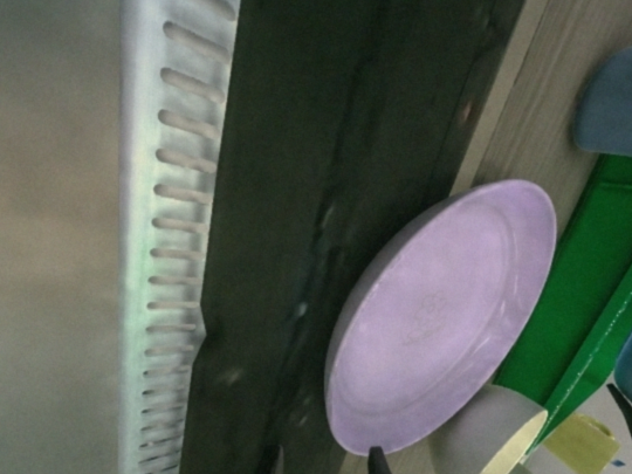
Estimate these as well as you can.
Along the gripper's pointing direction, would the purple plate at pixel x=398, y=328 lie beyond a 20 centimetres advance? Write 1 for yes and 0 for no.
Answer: 0
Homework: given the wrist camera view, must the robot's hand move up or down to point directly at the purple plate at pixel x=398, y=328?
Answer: Up
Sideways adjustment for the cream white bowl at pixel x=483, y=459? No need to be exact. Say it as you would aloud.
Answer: Twelve centimetres right
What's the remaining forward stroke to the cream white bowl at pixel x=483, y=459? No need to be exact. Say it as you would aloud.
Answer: Seven centimetres
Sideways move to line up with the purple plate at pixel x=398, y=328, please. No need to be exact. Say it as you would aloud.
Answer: Five centimetres right
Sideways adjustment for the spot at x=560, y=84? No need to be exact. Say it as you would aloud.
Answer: Fifteen centimetres right
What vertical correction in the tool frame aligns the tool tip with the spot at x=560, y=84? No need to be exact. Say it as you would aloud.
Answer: Eighteen centimetres up
